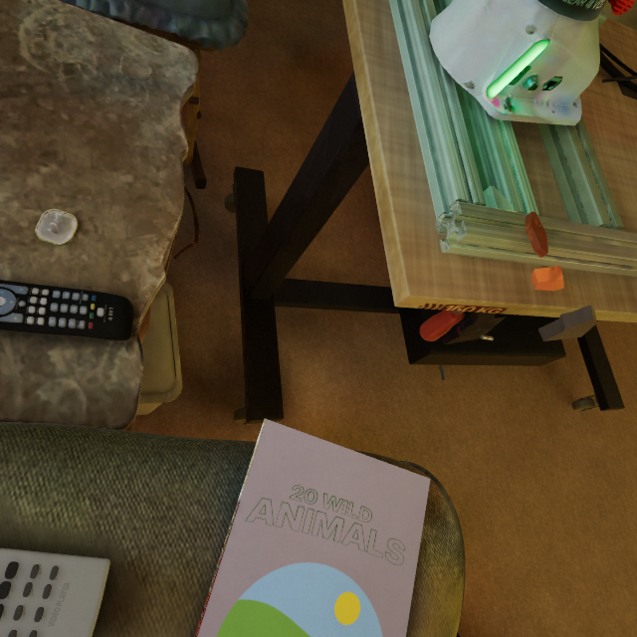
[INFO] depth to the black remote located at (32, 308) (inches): 18
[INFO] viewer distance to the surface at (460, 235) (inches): 19
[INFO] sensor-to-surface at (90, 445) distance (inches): 14
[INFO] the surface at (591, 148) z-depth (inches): 24
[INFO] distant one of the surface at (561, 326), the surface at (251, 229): surface at (251, 229)
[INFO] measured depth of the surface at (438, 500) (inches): 17
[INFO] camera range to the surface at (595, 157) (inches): 24
